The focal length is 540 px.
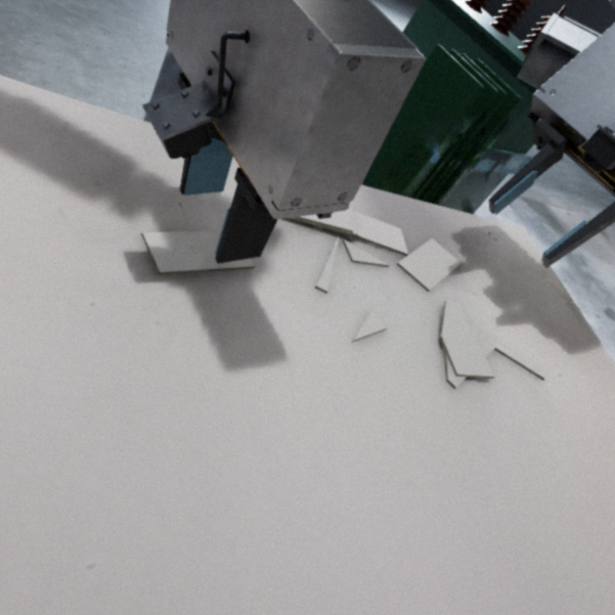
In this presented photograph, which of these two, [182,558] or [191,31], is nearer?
[182,558]

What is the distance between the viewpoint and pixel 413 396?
37.3 cm

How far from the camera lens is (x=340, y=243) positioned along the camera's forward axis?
0.457 metres

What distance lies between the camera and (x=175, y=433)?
0.906ft

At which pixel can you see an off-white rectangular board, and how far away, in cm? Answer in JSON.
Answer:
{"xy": [434, 265], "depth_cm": 49.0}

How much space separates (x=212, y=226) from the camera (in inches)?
15.62

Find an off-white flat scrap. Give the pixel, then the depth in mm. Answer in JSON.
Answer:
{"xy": [463, 365], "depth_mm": 408}

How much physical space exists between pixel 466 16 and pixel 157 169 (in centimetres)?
185.2

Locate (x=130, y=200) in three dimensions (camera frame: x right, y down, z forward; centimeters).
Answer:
(-12.4, -7.5, 37.5)

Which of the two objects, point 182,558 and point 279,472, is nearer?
point 182,558

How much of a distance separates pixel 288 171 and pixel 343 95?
0.040m

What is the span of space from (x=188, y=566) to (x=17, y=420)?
0.101 metres

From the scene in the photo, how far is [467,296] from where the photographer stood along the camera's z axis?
0.486m

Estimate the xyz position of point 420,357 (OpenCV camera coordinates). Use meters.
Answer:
(0.083, 0.037, 0.403)

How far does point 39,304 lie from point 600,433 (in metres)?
0.412

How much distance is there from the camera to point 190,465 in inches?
10.59

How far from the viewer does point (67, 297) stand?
0.979ft

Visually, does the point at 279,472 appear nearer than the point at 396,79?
No

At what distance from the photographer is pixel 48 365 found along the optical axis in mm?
267
